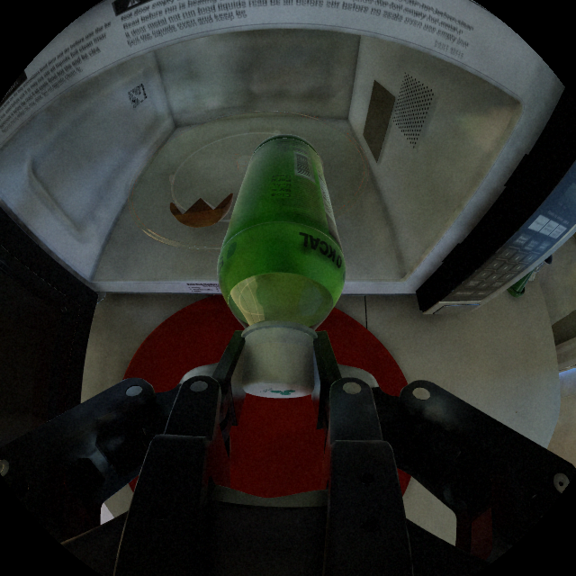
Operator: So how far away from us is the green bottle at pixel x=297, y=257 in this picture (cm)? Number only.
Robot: 9.1
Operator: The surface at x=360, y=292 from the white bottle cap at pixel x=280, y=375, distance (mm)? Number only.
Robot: 210
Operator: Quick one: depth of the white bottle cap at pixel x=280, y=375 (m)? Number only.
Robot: 0.075
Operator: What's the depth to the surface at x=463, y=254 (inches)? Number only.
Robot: 6.6
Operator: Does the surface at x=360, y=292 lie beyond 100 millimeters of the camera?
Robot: yes
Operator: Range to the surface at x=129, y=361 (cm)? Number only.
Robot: 25.0
